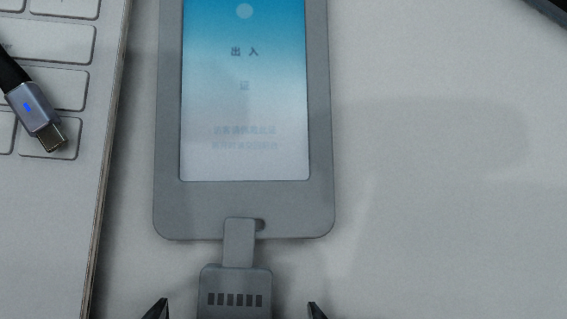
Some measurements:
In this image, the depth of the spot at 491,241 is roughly thirteen centimetres.
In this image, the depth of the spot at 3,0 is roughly eleven centimetres.
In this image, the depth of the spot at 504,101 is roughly fourteen centimetres.
